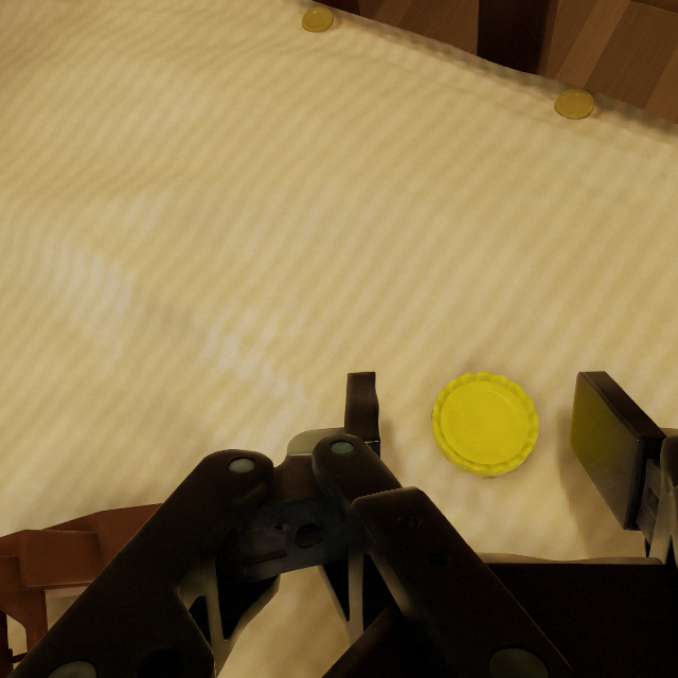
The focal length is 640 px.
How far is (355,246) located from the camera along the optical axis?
0.739 feet

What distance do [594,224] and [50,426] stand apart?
0.687 ft

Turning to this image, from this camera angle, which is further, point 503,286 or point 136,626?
point 503,286

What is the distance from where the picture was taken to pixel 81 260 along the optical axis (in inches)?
9.66

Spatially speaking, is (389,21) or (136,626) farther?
(389,21)

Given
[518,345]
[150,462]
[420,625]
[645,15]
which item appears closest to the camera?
[420,625]

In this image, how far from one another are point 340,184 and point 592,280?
0.092m

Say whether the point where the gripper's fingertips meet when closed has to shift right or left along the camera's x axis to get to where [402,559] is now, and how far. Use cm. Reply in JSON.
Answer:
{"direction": "left", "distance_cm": 2.7}

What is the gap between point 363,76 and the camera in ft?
0.833

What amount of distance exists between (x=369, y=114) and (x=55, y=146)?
0.133m

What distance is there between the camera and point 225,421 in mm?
224

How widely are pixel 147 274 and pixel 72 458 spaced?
0.241 feet

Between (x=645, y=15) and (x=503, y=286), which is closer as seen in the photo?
(x=503, y=286)

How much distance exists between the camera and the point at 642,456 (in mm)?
127

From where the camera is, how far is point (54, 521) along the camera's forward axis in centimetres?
23.5

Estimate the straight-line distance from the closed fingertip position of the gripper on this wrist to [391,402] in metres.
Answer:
0.041

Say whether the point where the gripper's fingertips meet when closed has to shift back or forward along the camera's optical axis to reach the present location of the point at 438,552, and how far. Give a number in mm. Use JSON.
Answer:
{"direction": "back", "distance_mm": 84}

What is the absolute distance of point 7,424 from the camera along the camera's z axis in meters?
0.246

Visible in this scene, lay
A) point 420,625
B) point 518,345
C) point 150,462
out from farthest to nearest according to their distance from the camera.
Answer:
point 150,462 → point 518,345 → point 420,625

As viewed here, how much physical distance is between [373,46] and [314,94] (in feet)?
0.135

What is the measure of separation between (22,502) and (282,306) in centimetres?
12.3

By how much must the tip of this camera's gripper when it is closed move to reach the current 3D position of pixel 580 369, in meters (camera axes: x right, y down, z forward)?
(0.039, -0.008, 0.028)

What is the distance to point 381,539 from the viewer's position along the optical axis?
87mm

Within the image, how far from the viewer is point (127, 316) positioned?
0.242 m

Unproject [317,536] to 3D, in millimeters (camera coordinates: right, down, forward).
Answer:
(-4, 37, 120)

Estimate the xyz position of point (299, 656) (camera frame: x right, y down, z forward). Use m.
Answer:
(-0.012, 0.097, 0.195)

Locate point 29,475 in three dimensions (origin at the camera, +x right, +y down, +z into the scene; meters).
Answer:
(-0.116, 0.051, 0.238)
